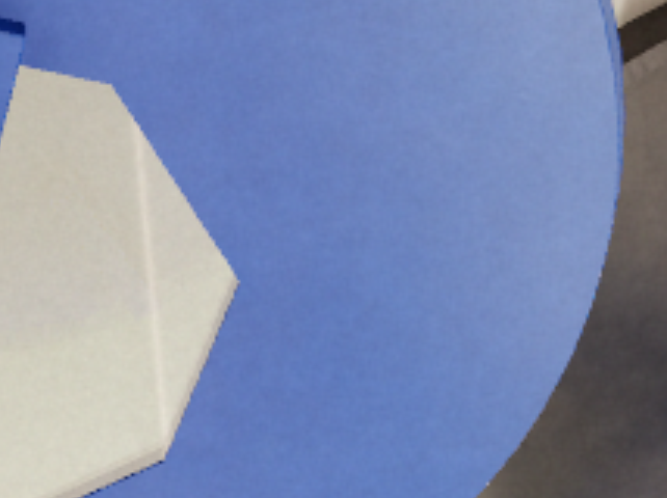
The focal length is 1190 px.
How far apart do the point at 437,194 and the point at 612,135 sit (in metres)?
0.026

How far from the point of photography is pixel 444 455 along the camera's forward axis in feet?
0.703

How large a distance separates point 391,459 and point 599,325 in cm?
7.5

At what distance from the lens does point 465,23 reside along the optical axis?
0.162 m

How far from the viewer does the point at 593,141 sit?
0.588 feet

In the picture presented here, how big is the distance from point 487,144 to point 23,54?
67mm

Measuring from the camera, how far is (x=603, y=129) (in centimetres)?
17.8

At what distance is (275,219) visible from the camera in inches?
6.88

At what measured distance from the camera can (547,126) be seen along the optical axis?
0.176m

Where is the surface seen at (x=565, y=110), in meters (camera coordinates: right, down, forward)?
(0.032, -0.020, 0.175)

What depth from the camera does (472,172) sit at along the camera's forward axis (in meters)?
0.178

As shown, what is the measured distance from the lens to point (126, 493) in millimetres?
203

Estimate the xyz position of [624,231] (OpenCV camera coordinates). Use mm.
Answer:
(64, -4, 275)

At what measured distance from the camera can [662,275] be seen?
262 millimetres

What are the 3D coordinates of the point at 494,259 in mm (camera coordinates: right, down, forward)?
(24, 2, 189)
